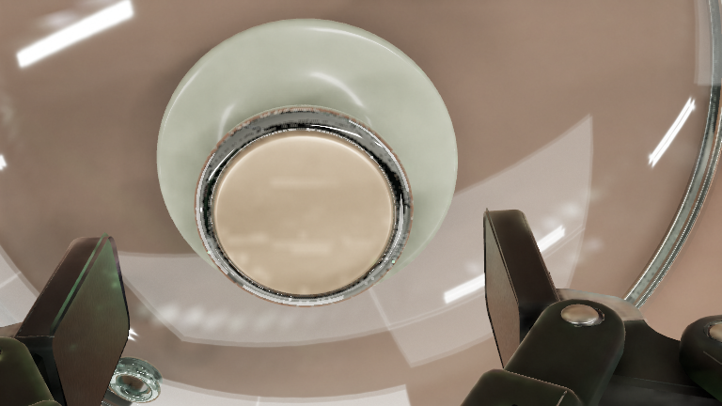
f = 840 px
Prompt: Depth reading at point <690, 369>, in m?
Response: 0.111

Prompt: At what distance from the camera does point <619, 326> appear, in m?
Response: 0.116

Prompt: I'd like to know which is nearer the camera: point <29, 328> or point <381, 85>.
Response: point <29, 328>

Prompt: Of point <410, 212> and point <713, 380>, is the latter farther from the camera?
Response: no

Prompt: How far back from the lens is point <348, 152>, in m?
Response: 0.169

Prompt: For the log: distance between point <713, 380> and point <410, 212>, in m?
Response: 0.081

